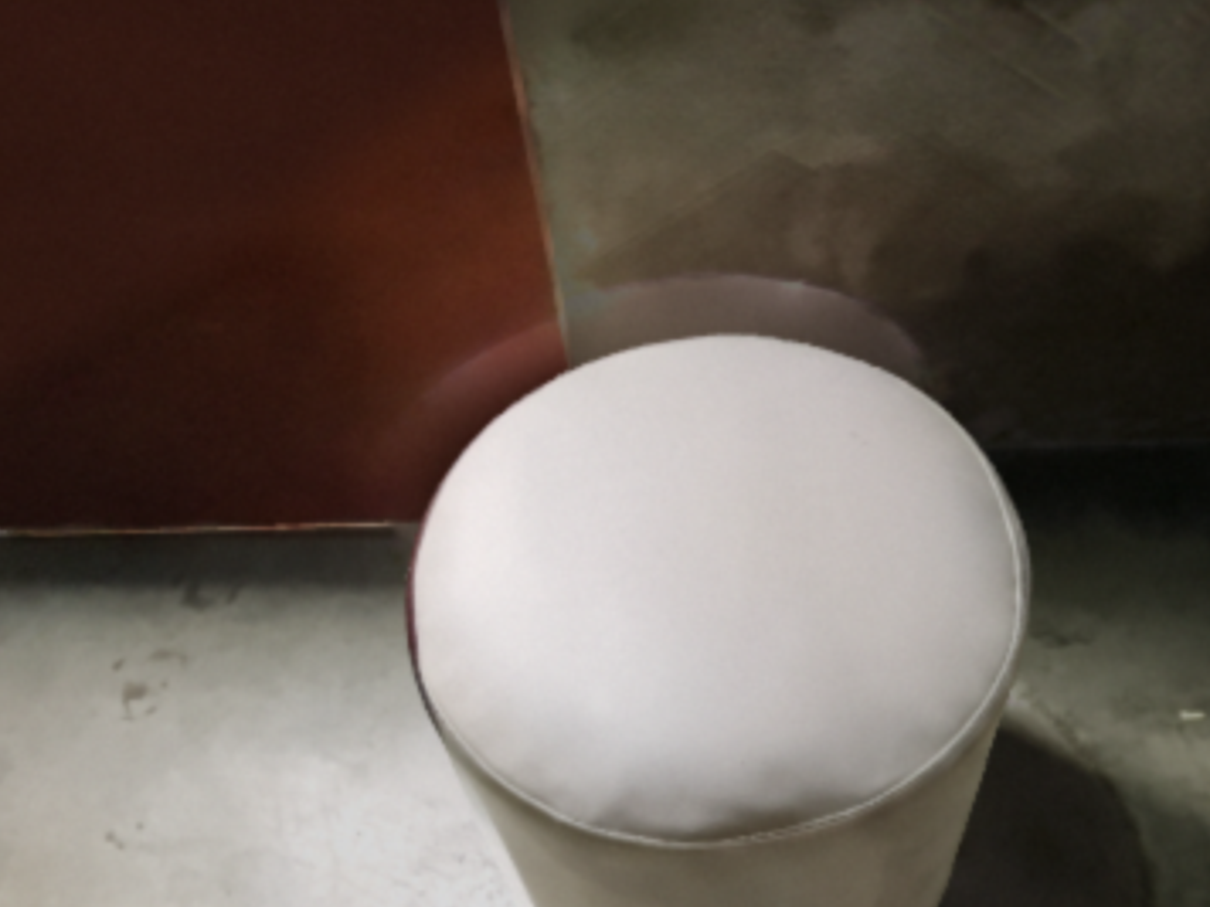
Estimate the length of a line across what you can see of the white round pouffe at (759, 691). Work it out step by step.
True span ≈ 40.1 cm
Endpoints: (408, 576), (985, 765)
Span in the image = √((985 - 408)² + (765 - 576)²) = 607 px
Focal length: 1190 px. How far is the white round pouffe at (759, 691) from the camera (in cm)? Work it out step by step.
Distance = focal length × true span / span in the image = 1190 × 40.1 / 607 = 78.6 cm
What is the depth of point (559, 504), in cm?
83.9
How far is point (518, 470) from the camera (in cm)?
86.7
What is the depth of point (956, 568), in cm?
76.7
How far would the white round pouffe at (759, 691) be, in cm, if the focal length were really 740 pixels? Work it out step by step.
Distance = focal length × true span / span in the image = 740 × 40.1 / 607 = 48.9 cm
